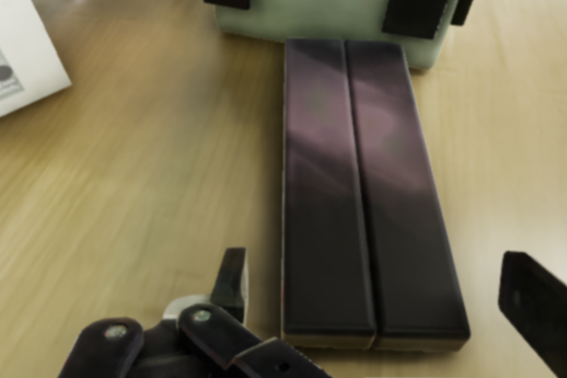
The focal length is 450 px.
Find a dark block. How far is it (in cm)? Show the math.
Location: (395, 239)
Endpoints: (283, 193), (438, 195)
Span in the image = sqrt((438 - 283)**2 + (195 - 193)**2) = 155 px
True span ~ 6.4 cm
Depth = focal length * true span / span in the image = 450 * 6.4 / 155 = 18.6 cm
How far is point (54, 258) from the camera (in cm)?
18.5
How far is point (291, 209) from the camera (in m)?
0.18
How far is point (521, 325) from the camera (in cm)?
13.9
